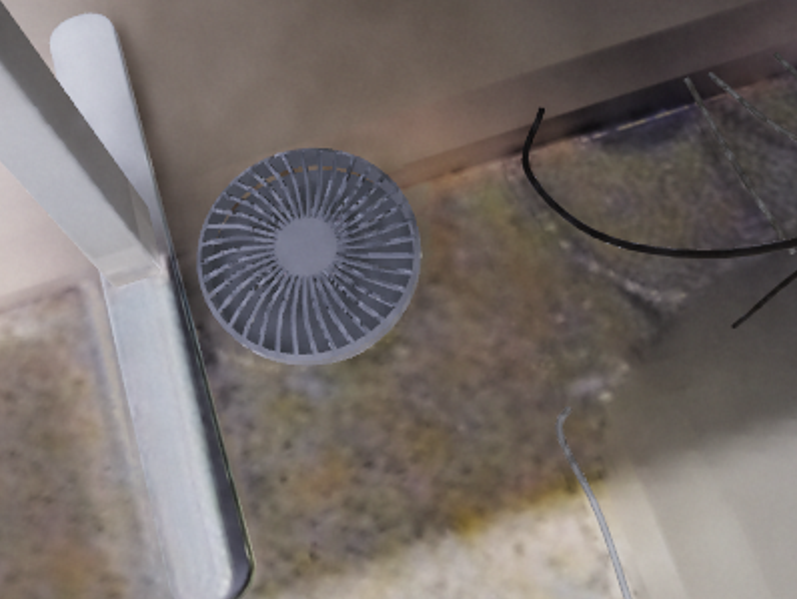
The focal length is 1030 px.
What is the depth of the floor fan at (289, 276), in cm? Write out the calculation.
Real span ≈ 20.9 cm
Edges: (230, 336), (390, 176)
Span in the image = √((390 - 230)² + (336 - 176)²) = 226 px
Depth = focal length × real span / span in the image = 1030 × 20.9 / 226 = 95.3 cm
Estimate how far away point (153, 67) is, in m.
1.158
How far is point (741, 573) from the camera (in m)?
0.878
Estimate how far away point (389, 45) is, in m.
1.153
